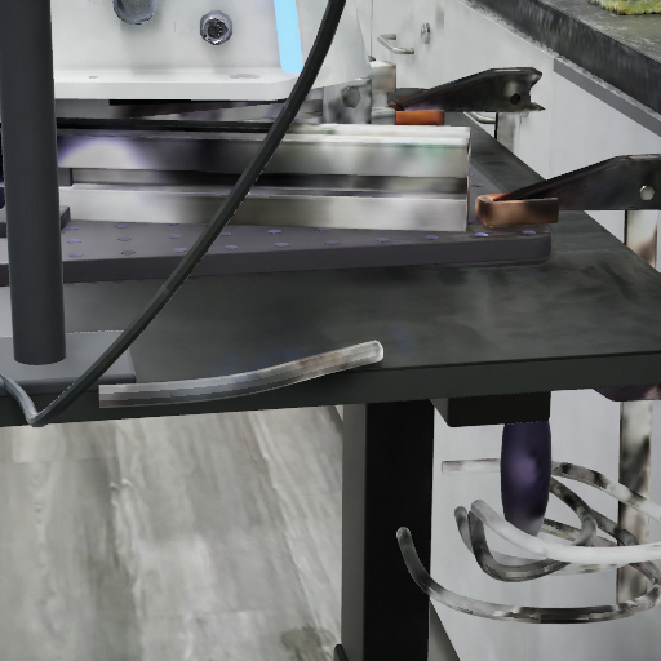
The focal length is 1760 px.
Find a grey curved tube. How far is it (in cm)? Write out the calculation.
Location: (196, 390)
Opposite edges: (99, 402), (383, 356)
Apparent size = √((383 - 99)² + (402 - 356)²) = 288 px
Real size ≈ 12.3 cm
Distance from the camera = focal length × real size / apparent size = 1760 × 12.3 / 288 = 75.2 cm
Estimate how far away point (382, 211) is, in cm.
89.5
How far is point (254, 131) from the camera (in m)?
0.918
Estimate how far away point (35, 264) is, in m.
0.717
